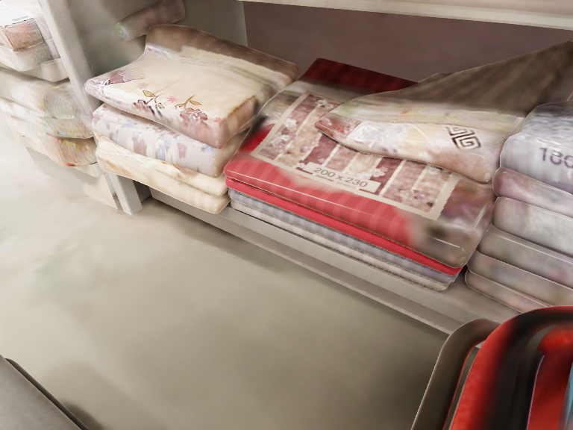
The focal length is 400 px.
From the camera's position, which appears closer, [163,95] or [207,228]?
[163,95]

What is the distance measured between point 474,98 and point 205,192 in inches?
15.85

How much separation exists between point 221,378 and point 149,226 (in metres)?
0.38

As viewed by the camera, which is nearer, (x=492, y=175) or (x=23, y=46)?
(x=492, y=175)

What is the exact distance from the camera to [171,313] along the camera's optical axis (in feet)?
2.10

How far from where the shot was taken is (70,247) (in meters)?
0.77

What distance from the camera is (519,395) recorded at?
0.632ft

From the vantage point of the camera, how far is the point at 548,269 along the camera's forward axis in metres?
0.41

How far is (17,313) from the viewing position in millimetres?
656

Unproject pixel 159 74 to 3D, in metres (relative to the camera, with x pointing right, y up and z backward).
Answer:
(-0.215, 0.238, -0.668)

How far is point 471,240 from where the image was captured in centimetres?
41.2

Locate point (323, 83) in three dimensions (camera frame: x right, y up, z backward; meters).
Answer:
(0.061, 0.219, -0.656)

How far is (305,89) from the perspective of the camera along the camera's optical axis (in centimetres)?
65.0

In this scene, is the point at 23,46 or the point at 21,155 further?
the point at 21,155

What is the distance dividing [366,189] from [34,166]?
916mm

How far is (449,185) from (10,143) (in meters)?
1.18

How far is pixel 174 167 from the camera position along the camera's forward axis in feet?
2.04
